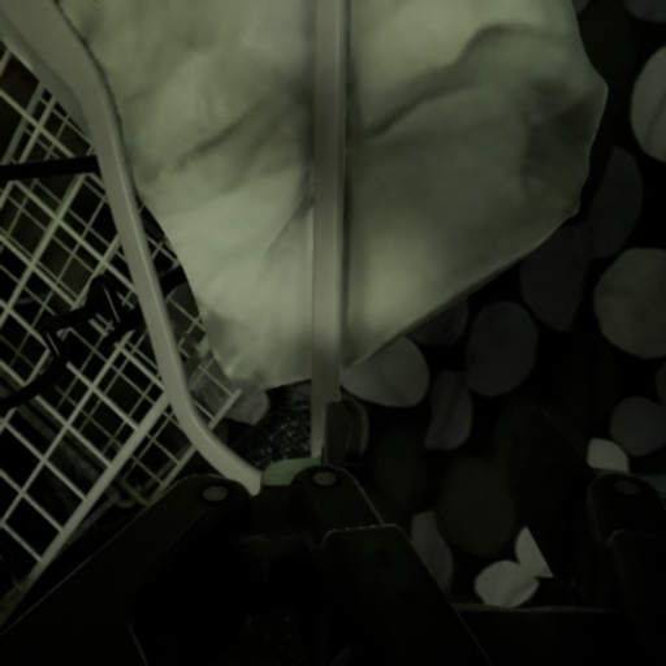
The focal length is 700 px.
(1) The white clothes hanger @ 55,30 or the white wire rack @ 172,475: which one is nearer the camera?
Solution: The white clothes hanger
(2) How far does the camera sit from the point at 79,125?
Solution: 0.266 meters
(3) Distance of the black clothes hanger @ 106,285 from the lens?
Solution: 0.298 meters
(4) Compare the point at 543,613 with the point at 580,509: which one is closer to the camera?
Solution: The point at 543,613
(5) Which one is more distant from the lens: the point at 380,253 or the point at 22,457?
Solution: The point at 22,457
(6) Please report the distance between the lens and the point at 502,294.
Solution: 0.582 meters
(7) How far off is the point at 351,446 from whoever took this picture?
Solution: 0.137 meters
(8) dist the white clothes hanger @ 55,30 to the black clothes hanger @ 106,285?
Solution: 0.099 meters
